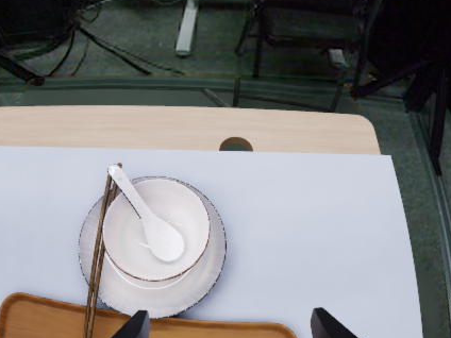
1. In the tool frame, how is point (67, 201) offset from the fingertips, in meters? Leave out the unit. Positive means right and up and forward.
[-0.21, -0.08, 0.29]
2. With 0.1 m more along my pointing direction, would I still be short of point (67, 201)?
yes
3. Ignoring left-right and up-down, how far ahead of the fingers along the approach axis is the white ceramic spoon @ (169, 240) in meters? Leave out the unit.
0.24
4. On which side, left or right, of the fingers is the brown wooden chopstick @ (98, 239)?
left
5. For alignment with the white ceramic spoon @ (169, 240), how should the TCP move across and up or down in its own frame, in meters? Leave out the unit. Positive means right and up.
[-0.06, -0.10]
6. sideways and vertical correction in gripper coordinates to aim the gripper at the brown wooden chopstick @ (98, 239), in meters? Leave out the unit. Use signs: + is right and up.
[-0.15, -0.10]
